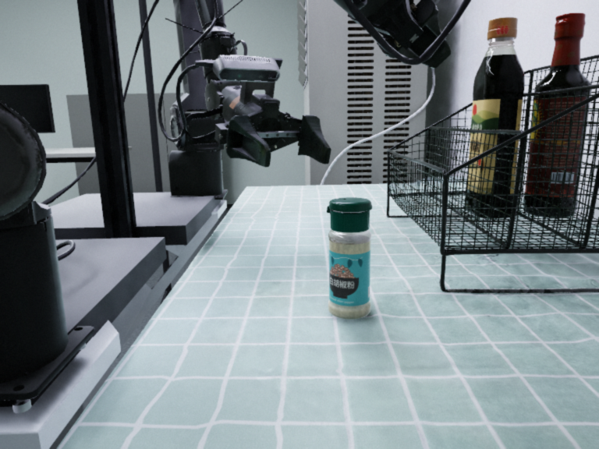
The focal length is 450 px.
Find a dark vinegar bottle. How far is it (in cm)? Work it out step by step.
Position in the image: (500, 58)
Edge pixels: (477, 72), (523, 75)
Span in pixels = √((523 − 477)² + (75 − 72)²) = 46 px
True span ≈ 5.5 cm
Distance = focal length × true span / span in pixels = 450 × 5.5 / 46 = 53.8 cm
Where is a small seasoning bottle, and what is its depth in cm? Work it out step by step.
Position in the image: (355, 300)
Edge pixels: (349, 233), (349, 319)
Span in pixels = 319 − 233 = 86 px
True span ≈ 7.6 cm
Distance = focal length × true span / span in pixels = 450 × 7.6 / 86 = 39.8 cm
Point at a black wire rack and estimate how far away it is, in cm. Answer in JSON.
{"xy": [444, 191], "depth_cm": 41.9}
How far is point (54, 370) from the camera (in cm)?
25.4
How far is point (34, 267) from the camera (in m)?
0.247
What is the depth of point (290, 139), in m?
0.618
